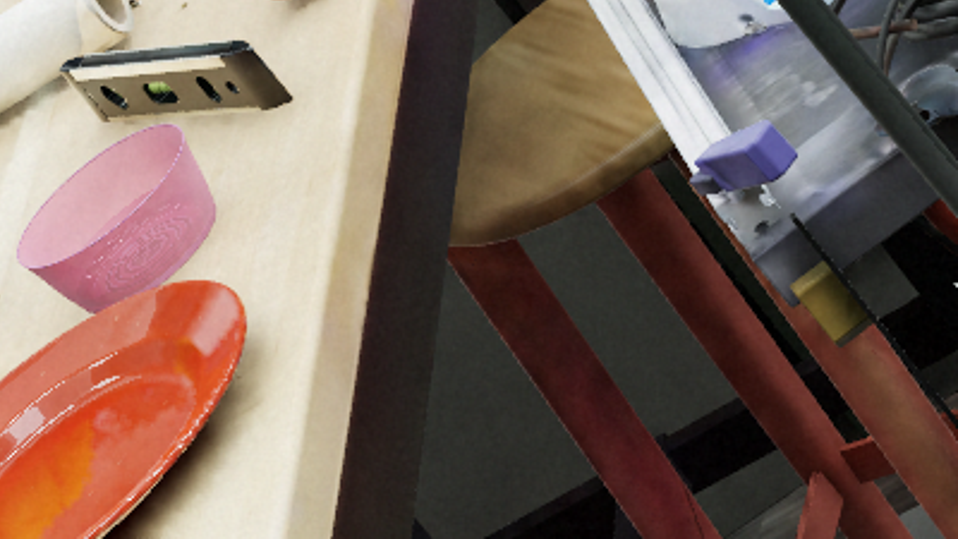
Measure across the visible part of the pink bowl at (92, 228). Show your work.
True span ≈ 10.8 cm
Edge pixels: (57, 289), (193, 153)
Span in pixels = sqrt((193 - 57)^2 + (289 - 153)^2) = 192 px
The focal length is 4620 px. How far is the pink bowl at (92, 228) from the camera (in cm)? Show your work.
Depth = focal length * true span / span in pixels = 4620 * 10.8 / 192 = 259.9 cm
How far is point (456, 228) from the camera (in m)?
3.212
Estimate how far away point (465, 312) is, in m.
3.994
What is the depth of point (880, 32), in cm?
222.2
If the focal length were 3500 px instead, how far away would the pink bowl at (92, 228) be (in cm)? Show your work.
Depth = focal length * true span / span in pixels = 3500 * 10.8 / 192 = 196.9 cm
